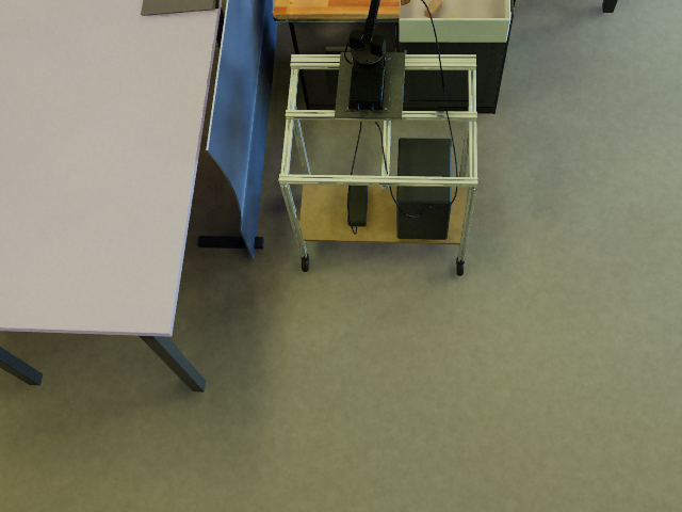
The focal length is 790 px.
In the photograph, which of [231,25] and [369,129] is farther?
[369,129]

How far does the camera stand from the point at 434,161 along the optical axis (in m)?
2.359

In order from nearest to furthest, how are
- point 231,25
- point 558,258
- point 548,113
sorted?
point 231,25 < point 558,258 < point 548,113

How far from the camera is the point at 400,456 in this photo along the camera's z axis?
244.6 centimetres

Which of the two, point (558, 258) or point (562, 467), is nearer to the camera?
point (562, 467)

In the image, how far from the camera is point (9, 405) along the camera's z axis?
8.525 feet

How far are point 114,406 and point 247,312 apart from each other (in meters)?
0.525

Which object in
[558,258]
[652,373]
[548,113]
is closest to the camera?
[652,373]

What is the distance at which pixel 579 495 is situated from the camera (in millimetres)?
2362

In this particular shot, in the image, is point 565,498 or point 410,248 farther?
point 410,248

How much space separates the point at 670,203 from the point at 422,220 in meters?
0.938

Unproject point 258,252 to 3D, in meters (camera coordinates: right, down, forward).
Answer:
(-0.287, -0.013, 2.759)

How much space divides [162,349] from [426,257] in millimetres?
988

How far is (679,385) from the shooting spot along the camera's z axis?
8.111 ft

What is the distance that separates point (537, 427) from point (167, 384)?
1.184m

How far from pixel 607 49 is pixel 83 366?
7.261ft

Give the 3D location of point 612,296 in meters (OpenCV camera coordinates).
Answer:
(0.889, 0.131, 2.605)

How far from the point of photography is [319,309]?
265.7 cm

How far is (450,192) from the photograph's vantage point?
231.4 centimetres

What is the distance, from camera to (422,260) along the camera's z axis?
2703 millimetres

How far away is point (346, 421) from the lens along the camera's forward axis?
2.500 m

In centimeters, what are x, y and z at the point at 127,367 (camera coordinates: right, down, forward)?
(-70.5, 36.8, 262.3)

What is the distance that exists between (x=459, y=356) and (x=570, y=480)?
0.496 metres
